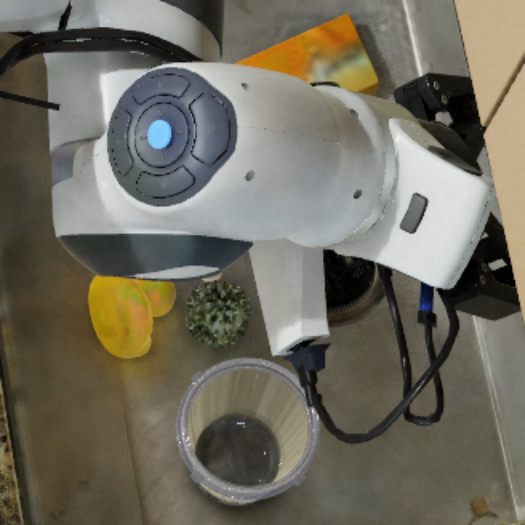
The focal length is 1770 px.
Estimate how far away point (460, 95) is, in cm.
109.1
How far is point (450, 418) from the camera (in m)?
1.452
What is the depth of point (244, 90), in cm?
86.6
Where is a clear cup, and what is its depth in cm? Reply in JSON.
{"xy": [236, 423], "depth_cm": 142.7}
